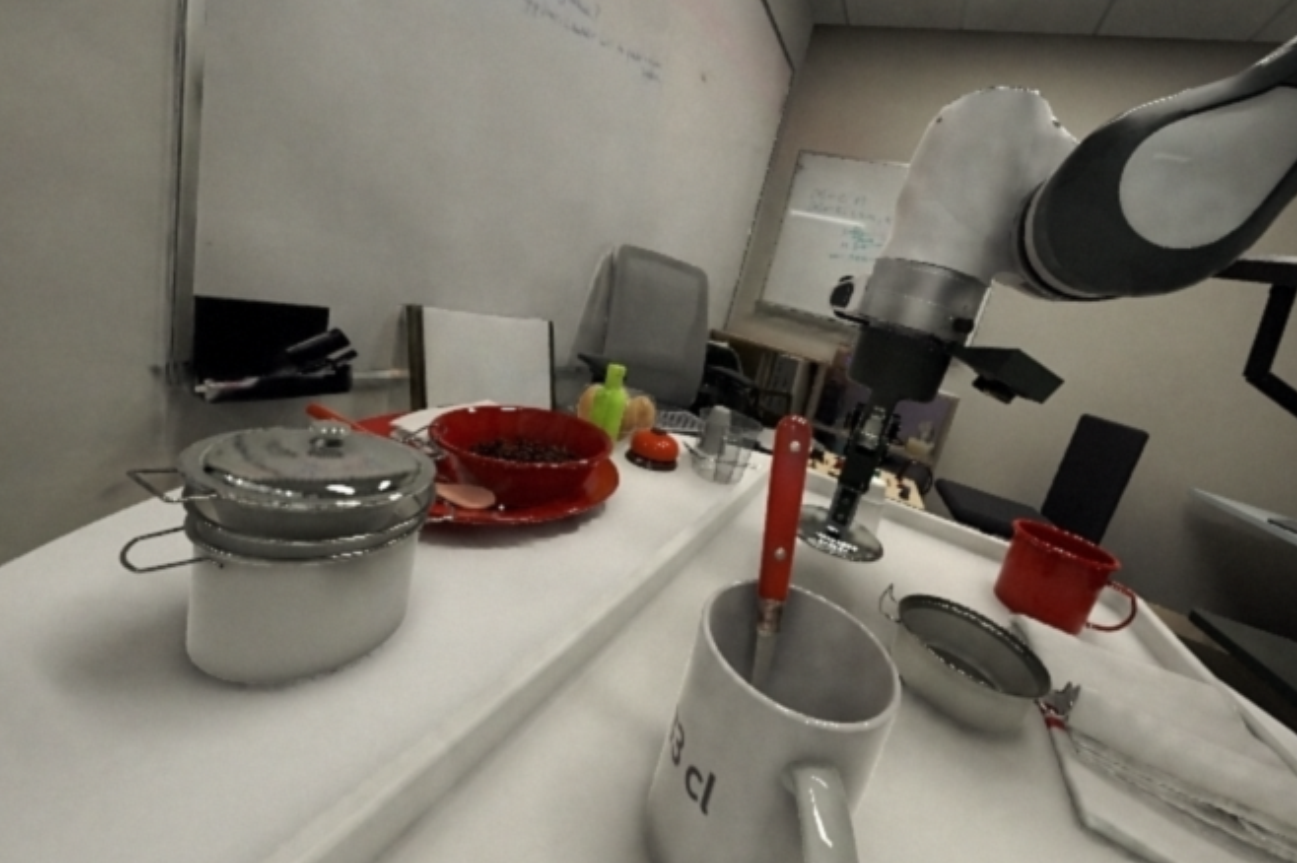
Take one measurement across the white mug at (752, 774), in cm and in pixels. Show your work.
True span ≈ 7.9 cm
Opposite edges: (660, 758), (864, 794)
Span in the image = √((864 - 660)² + (794 - 758)²) = 207 px
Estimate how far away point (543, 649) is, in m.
0.25
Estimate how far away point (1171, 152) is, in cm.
23.7
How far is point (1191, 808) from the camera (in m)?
0.28
